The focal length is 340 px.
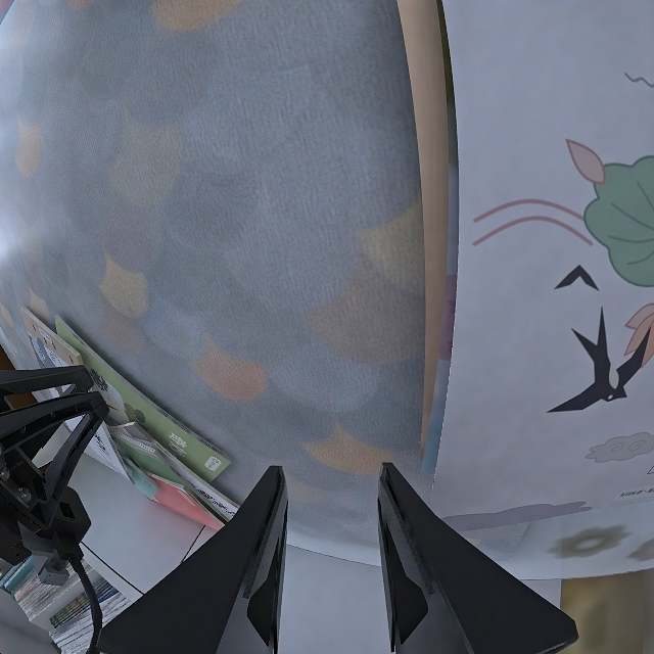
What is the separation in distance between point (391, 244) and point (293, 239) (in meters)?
0.042

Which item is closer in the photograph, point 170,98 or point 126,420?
point 170,98

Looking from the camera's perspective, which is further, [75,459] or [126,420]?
[126,420]

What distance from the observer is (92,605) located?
0.369 feet

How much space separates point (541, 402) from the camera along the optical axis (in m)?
0.091

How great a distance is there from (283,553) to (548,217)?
0.121m

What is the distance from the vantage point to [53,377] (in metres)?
0.148

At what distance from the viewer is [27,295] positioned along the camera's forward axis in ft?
0.957

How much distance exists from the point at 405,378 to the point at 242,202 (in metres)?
0.114

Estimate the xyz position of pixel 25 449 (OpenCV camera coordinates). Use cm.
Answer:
(-18.8, 7.6, 14.2)

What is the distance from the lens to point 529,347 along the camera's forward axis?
84mm

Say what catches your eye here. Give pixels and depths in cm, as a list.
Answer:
- white orange book (52, 343): 28.6 cm
- green book (147, 463): 35.0 cm
- pinkish red book (183, 503): 38.7 cm

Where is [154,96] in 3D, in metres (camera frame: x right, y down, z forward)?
(-0.082, -0.109, 0.121)

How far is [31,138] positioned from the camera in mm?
159

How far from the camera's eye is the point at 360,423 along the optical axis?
7.71 inches

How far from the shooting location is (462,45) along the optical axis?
0.056 metres

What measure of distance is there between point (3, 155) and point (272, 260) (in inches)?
11.80

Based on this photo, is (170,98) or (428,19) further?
(170,98)
